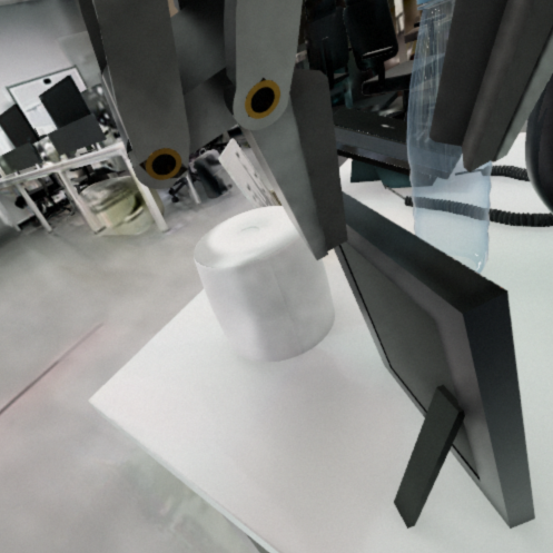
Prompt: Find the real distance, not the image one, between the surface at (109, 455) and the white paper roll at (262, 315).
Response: 125.1cm

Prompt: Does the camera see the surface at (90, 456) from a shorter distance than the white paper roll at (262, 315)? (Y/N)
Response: N

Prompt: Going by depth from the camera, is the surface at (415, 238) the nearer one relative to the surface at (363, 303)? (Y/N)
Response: Y

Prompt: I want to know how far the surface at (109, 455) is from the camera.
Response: 115.9cm

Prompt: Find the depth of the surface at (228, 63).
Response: 5.0cm

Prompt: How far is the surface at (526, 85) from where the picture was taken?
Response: 9.6cm

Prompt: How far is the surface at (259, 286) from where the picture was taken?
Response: 25.9cm

